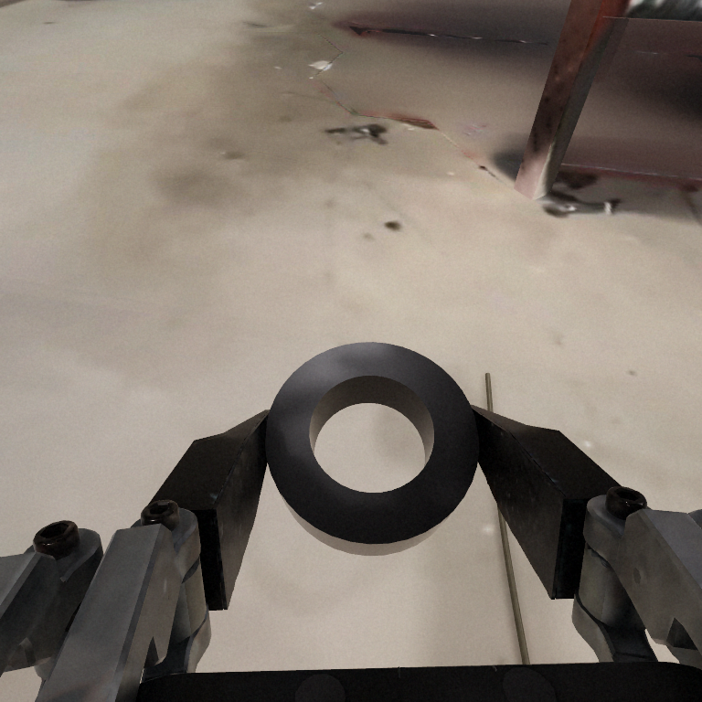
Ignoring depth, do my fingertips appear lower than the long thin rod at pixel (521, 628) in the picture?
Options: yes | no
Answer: no
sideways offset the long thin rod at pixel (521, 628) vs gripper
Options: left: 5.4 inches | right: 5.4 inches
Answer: right: 5.4 inches
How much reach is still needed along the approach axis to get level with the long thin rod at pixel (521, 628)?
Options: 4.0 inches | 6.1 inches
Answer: 6.1 inches
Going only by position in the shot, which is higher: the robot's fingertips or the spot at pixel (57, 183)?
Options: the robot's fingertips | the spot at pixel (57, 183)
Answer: the spot at pixel (57, 183)
